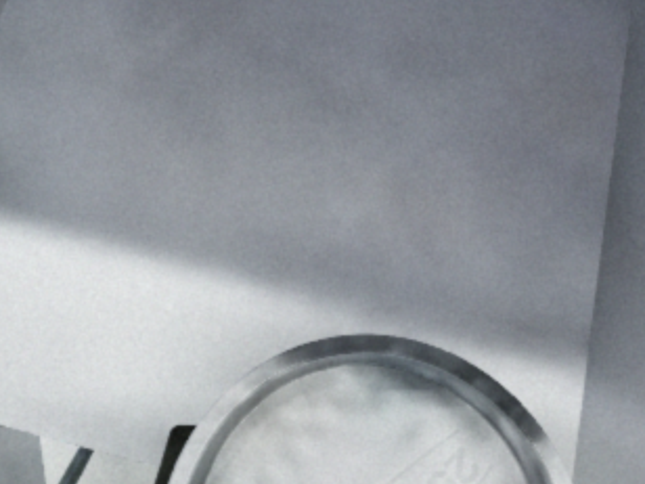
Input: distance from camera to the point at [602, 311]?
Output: I'd say 232 mm.
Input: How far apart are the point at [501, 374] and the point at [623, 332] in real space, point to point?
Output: 41 mm
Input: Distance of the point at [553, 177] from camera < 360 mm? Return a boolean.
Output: True
